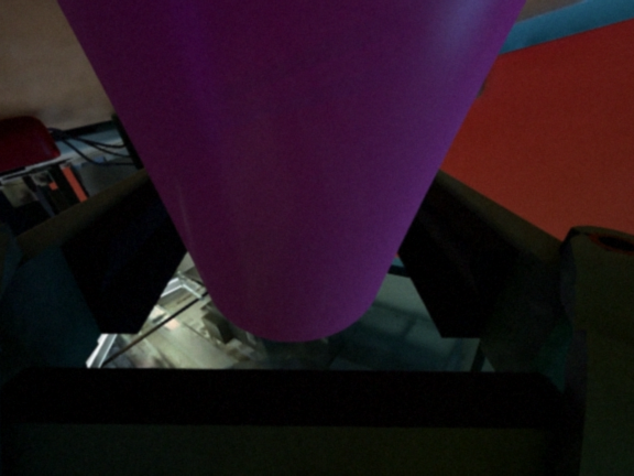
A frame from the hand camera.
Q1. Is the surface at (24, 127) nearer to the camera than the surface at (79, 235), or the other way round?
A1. The surface at (79, 235).

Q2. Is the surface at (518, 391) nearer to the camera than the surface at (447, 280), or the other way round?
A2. The surface at (518, 391).

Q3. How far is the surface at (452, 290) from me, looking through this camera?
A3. Around 6.3cm.

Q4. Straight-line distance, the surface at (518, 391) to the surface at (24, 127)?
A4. Around 46.2cm.

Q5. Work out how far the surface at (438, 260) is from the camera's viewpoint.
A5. Around 7.0cm.

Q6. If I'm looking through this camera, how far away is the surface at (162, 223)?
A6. Around 7.6cm.

